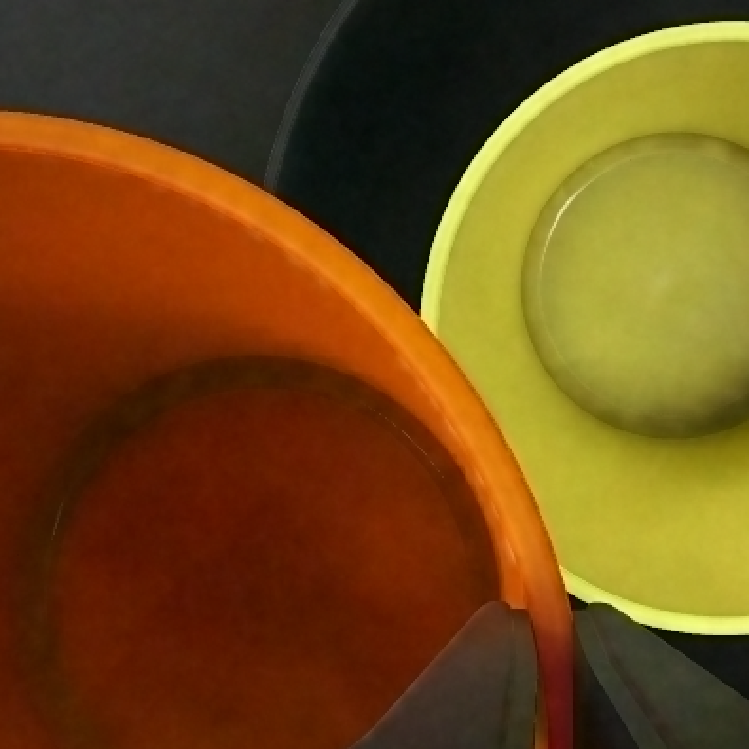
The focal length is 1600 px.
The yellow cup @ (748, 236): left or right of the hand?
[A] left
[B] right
[B] right
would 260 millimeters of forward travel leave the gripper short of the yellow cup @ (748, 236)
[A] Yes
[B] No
[B] No
